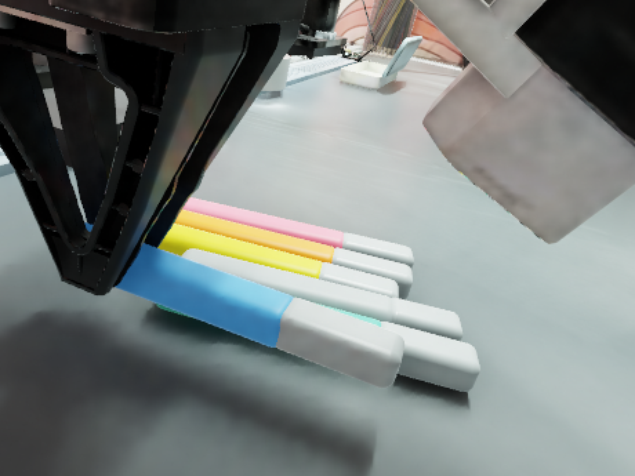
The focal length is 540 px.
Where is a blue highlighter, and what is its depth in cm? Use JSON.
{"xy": [258, 318], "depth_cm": 13.0}
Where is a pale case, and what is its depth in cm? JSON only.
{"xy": [373, 69], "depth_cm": 75.6}
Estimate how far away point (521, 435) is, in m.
0.14
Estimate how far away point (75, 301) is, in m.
0.16
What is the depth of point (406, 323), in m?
0.16
